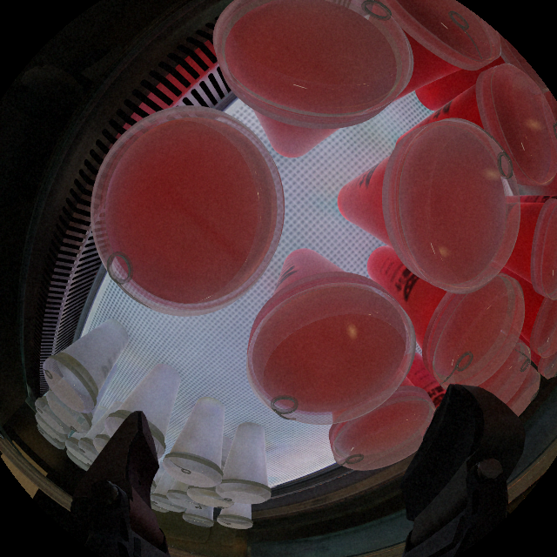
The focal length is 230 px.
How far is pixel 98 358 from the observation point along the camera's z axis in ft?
0.751

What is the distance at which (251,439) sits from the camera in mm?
339

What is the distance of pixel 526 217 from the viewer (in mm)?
108

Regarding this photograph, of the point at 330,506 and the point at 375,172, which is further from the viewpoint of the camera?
the point at 330,506

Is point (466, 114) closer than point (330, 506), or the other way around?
point (466, 114)

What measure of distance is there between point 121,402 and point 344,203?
578 mm

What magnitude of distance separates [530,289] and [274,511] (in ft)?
2.480

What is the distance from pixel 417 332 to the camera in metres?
0.143

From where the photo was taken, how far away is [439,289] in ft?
0.414

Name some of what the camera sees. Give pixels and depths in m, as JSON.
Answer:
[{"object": "pink cup", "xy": [302, 332], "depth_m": 0.090}, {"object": "white cup", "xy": [78, 363], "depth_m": 0.193}]

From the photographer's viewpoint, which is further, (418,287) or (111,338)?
(111,338)

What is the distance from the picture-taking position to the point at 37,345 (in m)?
0.224

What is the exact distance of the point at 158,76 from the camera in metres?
0.126

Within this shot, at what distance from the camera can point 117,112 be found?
0.441 feet

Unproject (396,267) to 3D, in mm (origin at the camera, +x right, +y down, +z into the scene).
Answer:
(114, -10, 199)

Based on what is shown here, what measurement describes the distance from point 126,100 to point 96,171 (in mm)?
75

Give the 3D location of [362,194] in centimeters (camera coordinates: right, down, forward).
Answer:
(6.0, -6.0, 14.7)

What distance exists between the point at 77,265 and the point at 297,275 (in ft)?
0.925
